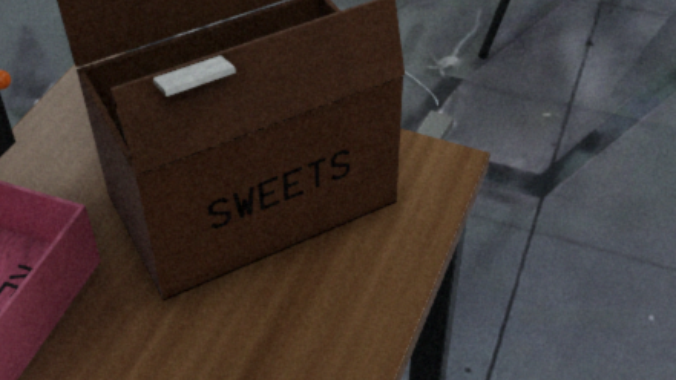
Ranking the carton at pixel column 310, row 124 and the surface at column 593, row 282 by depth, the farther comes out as the surface at column 593, row 282.
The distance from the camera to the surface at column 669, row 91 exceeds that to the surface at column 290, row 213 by 150 cm.
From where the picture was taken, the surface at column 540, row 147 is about 200 cm away.
